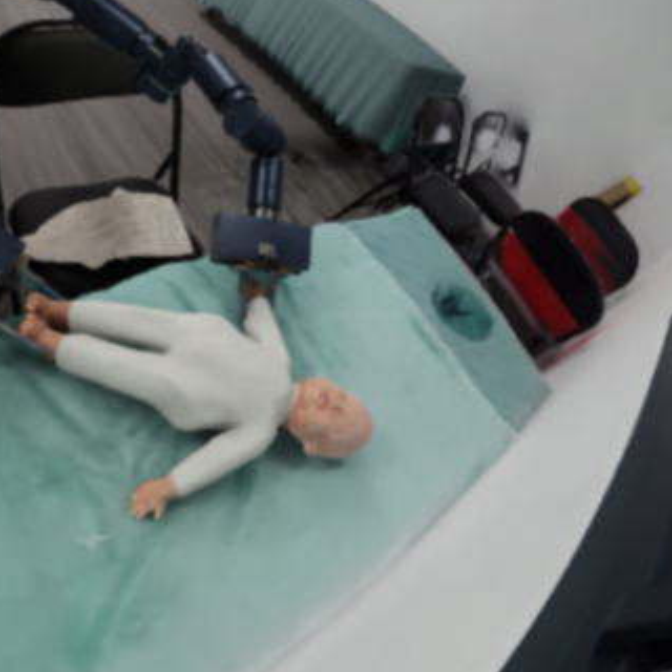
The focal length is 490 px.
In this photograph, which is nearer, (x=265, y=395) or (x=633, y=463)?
(x=633, y=463)

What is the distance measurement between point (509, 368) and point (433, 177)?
3.785ft

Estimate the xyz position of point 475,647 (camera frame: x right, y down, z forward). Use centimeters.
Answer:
(12.6, 25.0, 34.1)

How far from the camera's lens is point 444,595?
0.49 metres

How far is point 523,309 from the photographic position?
71.83 inches

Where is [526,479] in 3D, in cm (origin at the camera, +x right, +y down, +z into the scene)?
(30.2, 21.4, 71.1)

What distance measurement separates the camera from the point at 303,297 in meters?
0.89

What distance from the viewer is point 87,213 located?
101.7 cm

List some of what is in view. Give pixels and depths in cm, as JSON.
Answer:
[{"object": "printed baby jacket", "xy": [95, 234], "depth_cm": 98.9}, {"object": "baby doll", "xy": [236, 370], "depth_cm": 61.2}]

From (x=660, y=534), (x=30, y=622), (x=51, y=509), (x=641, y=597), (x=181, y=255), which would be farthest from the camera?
(x=181, y=255)

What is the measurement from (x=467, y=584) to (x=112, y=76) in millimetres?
1220

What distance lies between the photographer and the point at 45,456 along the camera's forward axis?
0.52 meters

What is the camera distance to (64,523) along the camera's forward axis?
492 mm

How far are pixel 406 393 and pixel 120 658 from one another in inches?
25.30

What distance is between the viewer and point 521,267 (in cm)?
169.2

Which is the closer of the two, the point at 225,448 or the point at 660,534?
the point at 660,534

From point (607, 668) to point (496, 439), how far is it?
0.76 metres

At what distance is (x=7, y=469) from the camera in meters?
0.48
